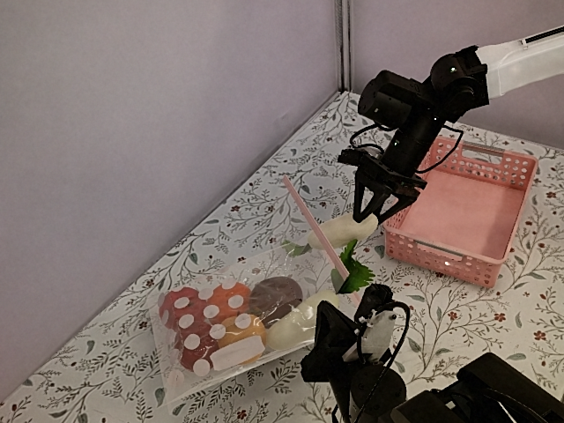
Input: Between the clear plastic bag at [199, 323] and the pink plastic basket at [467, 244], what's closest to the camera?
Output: clear plastic bag
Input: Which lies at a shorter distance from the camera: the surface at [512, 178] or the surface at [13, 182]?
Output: surface at [13, 182]
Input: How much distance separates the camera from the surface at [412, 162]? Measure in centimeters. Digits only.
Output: 81.5
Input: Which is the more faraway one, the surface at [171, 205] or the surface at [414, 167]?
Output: surface at [171, 205]
